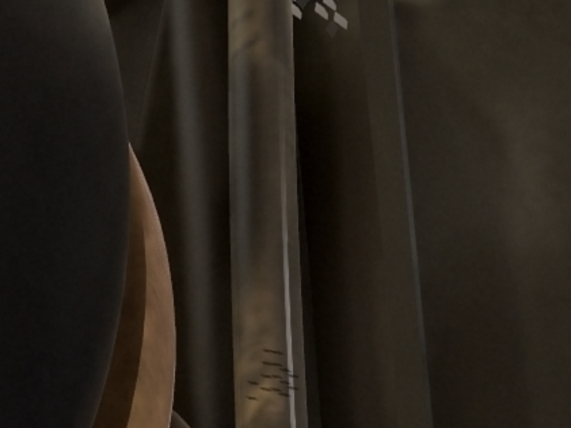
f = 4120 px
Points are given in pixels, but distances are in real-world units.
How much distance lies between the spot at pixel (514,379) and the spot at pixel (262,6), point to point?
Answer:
It comes to 0.051 m.
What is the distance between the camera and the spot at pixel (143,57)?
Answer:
Its depth is about 0.448 m.
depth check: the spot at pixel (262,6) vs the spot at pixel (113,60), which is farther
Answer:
It's the spot at pixel (262,6).
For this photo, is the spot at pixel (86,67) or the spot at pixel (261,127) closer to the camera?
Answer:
The spot at pixel (86,67) is in front.
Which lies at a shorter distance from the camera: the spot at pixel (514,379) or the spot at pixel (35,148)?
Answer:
Should be the spot at pixel (35,148).
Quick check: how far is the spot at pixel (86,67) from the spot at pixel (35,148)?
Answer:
Close to 0.015 m.
